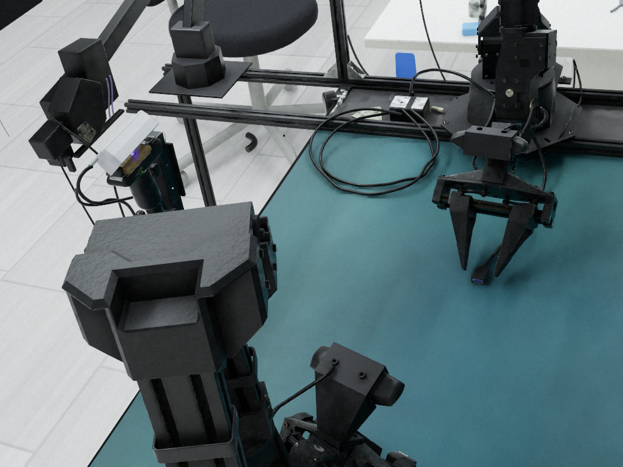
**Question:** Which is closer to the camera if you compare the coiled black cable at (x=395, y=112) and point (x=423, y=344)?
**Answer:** Point (x=423, y=344)

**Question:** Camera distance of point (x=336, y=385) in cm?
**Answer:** 70.7cm

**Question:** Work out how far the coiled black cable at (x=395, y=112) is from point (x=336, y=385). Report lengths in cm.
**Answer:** 75.9cm

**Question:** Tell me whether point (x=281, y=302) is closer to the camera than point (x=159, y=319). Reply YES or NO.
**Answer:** NO

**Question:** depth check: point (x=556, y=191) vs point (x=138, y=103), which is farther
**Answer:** Point (x=138, y=103)

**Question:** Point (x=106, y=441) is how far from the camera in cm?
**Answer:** 93.6cm

